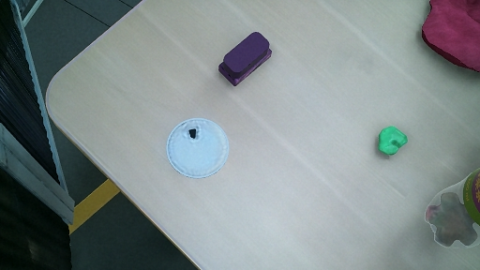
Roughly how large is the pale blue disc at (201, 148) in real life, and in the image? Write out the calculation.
Actual size: about 7.1 cm
Edges: (168, 148), (226, 148)
Size in the image = 226 - 168 = 58 px
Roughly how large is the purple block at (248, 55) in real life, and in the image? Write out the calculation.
Actual size: about 7.0 cm
Edges: (224, 76), (267, 39)
Size in the image = sqrt((267 - 224)^2 + (76 - 39)^2) = 57 px
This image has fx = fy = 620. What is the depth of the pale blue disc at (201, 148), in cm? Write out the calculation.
Distance = focal length * actual size / size in the image = 620 * 7.1 / 58 = 75.9 cm
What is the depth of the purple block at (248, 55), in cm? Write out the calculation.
Distance = focal length * actual size / size in the image = 620 * 7.0 / 57 = 76.1 cm
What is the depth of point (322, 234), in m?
0.72
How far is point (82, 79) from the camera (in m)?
0.77
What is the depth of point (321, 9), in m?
0.82
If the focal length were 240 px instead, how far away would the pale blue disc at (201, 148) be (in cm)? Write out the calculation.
Distance = focal length * actual size / size in the image = 240 * 7.1 / 58 = 29.4 cm
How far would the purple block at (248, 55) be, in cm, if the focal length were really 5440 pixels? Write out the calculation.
Distance = focal length * actual size / size in the image = 5440 * 7.0 / 57 = 668.1 cm
